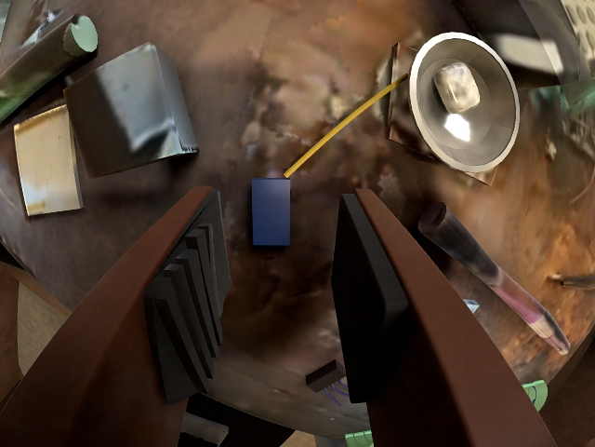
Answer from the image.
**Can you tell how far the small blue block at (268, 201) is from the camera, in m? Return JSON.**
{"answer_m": 0.072}

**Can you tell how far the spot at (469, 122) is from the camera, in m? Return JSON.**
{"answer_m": 0.067}

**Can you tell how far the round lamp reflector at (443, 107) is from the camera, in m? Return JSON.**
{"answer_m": 0.066}

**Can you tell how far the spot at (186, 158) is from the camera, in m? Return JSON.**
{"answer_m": 0.073}

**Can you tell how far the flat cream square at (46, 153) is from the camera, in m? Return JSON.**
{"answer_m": 0.066}

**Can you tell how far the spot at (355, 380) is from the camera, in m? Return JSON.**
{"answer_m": 0.039}

